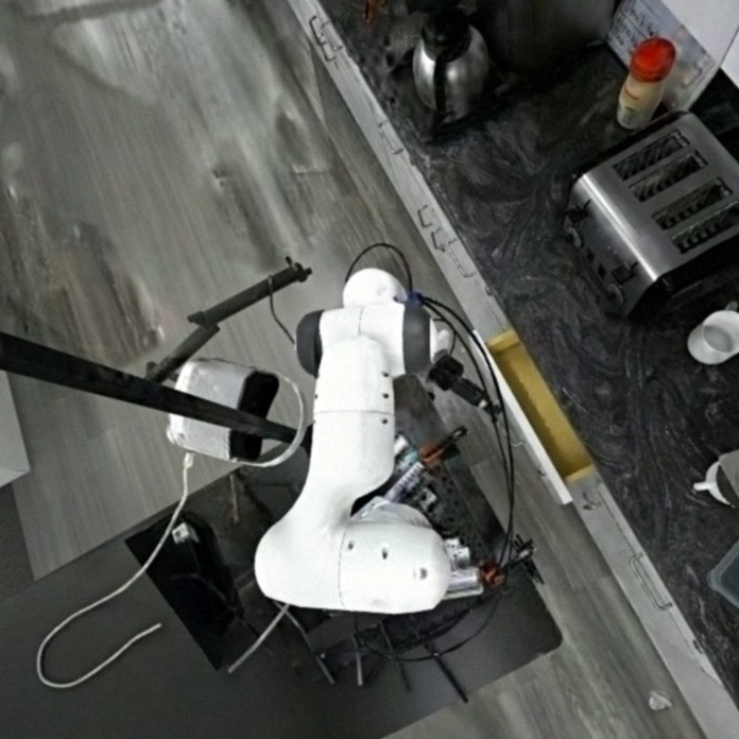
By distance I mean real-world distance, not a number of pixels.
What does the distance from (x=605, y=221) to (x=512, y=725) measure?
5.151 feet

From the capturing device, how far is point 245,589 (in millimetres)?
1141

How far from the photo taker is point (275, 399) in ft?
7.010

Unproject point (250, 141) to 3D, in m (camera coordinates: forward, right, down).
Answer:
(2.458, -0.538, -1.026)

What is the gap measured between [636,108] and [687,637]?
1.048 m

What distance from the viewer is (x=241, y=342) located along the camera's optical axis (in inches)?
87.84

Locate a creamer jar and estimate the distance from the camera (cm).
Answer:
(634,103), 106.1 cm

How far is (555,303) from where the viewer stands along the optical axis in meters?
1.089

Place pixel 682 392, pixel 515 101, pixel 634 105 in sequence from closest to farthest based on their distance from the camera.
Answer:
pixel 682 392 < pixel 634 105 < pixel 515 101

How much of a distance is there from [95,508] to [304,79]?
206.1cm

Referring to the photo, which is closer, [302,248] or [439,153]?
[439,153]

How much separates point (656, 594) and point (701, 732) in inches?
32.85

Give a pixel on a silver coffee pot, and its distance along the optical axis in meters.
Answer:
(464,53), 1.118 meters

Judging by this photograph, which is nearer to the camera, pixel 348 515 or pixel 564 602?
pixel 348 515

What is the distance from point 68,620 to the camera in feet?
3.985

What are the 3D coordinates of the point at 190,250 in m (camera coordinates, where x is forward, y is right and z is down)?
(2.396, -0.784, -0.525)

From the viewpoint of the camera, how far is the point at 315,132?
238.7cm

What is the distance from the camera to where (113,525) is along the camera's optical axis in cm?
217.5

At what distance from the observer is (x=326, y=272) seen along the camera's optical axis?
7.265ft
